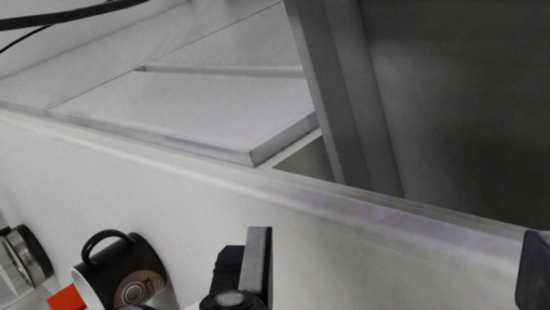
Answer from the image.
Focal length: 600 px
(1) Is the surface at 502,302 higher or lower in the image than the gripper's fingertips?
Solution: Lower
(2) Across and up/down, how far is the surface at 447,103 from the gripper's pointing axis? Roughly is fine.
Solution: 11 centimetres right, then 3 centimetres down
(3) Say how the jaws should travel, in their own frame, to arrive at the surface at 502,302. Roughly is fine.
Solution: 9 centimetres right, then 10 centimetres down, then 14 centimetres forward
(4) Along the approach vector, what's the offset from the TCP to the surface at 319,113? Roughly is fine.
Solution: Roughly 43 centimetres
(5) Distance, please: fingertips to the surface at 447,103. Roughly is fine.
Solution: Roughly 41 centimetres
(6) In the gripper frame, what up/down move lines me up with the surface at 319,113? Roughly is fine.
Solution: 5 centimetres down
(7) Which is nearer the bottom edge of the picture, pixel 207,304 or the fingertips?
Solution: Pixel 207,304
